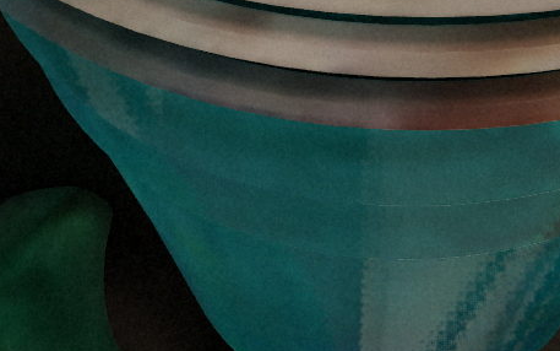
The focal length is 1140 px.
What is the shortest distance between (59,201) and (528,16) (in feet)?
0.62

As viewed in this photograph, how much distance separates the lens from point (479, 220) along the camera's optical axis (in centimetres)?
9.3

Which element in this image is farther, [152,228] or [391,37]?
[152,228]

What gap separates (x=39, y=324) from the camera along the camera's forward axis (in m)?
0.23

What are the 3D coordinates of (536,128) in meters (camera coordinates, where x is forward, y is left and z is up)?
(0.078, -0.018, 0.003)

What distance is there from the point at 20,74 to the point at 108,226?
0.142 ft

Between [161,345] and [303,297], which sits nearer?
[303,297]

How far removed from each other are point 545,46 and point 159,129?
0.04 m

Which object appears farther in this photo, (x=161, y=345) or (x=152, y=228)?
(x=161, y=345)

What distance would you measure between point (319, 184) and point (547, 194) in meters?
0.02

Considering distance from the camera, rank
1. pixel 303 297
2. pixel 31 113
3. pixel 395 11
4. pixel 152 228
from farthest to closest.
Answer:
pixel 152 228 > pixel 31 113 > pixel 303 297 > pixel 395 11

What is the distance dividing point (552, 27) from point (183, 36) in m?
0.02

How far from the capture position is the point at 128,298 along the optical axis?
0.28m

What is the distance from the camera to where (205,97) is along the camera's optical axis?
7.4 centimetres

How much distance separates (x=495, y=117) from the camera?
0.07m

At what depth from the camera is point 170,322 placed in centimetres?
28.9

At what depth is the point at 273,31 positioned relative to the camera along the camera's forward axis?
2.67 inches

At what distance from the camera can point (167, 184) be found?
0.10 m

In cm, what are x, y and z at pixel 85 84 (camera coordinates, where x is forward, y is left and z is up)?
(9.2, 1.5, 0.7)

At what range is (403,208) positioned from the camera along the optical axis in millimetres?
91

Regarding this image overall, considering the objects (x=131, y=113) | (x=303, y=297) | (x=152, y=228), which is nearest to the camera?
(x=131, y=113)

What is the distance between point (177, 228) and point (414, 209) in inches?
1.50

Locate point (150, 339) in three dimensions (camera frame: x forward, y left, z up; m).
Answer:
(0.298, 0.034, -0.043)
